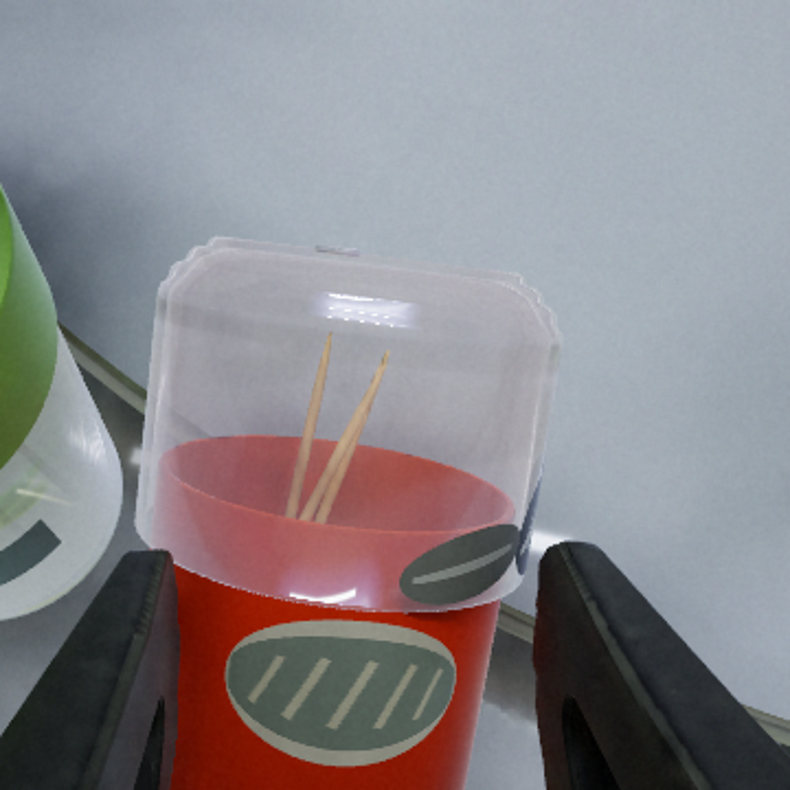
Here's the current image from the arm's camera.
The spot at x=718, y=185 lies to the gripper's right.
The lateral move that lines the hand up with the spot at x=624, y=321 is 4.9cm to the right.
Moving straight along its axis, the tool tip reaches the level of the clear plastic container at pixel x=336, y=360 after 0.7cm.
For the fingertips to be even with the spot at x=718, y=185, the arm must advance 8.8cm.
